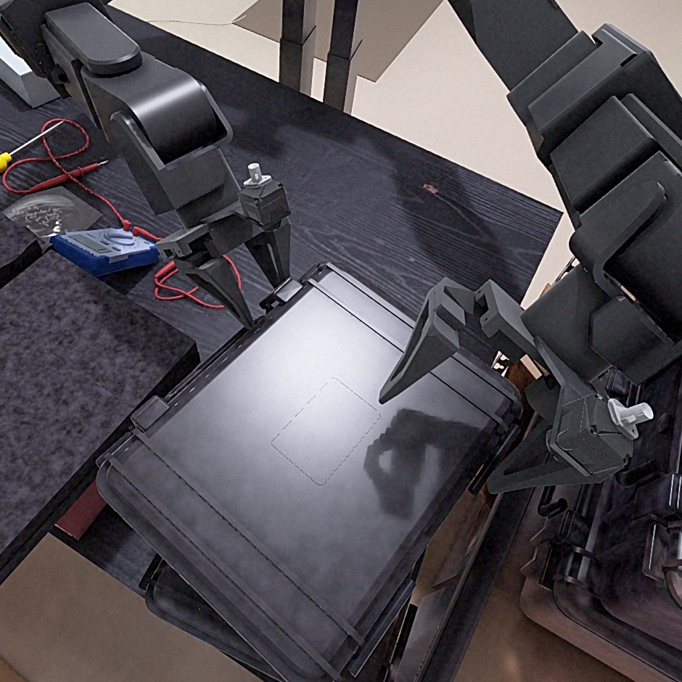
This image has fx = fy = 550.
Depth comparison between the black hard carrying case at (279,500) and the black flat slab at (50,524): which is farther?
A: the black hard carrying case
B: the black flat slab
B
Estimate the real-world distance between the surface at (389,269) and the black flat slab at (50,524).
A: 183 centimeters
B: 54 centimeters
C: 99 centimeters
B
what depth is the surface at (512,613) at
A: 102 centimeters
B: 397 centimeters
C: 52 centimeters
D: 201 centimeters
C
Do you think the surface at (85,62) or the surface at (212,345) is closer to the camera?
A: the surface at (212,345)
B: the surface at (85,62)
B
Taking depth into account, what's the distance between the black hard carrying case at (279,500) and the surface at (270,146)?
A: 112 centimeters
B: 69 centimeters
B
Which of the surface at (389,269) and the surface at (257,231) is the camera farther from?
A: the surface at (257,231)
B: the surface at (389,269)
B
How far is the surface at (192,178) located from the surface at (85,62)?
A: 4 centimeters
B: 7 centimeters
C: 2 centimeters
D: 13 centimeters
D
